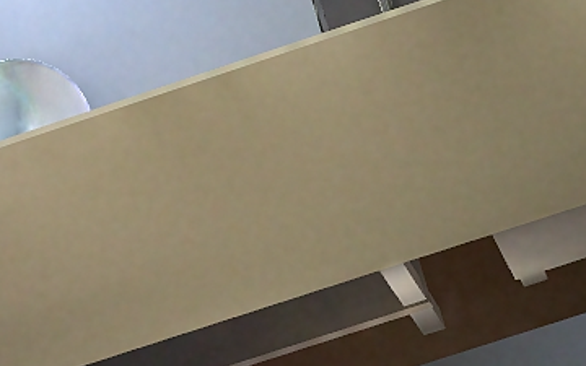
What is the depth value of the point at (212,28)?
A) 0.73 m
B) 2.34 m
C) 4.20 m
D) 1.31 m
=> C) 4.20 m
Checking: how far is the point at (186,18) from my camera right now?
A) 4.21 m
B) 6.32 m
C) 9.51 m
=> A) 4.21 m
For this image, determine the depth of the point at (205,47).
A) 4.19 m
B) 2.12 m
=> A) 4.19 m
How far away from the viewer does the point at (297,21) sit?
A) 6.59 m
B) 4.17 m
=> B) 4.17 m
What's the range from the camera to the point at (72,77)?
A) 2.74 m
B) 4.22 m
=> B) 4.22 m
